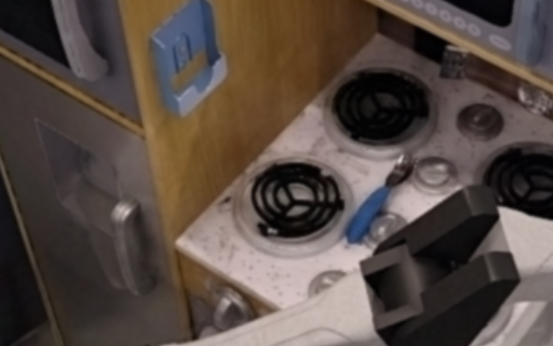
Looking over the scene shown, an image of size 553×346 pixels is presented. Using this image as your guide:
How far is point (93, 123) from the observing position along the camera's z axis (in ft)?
4.552

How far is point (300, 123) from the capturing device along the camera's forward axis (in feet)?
5.070

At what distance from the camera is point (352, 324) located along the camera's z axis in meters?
1.040

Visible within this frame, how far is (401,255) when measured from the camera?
41.40 inches

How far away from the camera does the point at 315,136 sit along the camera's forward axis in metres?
1.532

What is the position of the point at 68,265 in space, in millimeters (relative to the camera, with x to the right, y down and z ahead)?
(-266, 118, 1715)

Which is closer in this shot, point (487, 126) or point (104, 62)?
point (104, 62)

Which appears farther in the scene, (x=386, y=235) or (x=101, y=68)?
(x=386, y=235)

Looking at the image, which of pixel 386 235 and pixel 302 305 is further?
pixel 386 235

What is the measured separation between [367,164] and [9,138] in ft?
1.365

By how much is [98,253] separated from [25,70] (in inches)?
11.89

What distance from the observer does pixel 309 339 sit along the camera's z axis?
105.3cm

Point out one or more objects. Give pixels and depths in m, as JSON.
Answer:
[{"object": "hanging slotted turner", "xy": [447, 51], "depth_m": 1.485}, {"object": "knob", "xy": [225, 309], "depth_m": 1.435}, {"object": "blue-handled fork", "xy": [370, 207], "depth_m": 1.440}]

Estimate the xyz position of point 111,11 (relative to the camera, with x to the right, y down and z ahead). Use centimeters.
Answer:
(-14.8, -14.5, 120.5)

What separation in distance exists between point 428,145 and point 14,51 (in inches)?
18.51

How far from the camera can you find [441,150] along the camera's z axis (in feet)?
4.953

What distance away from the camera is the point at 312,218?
1.437 m

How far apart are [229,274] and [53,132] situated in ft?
0.891
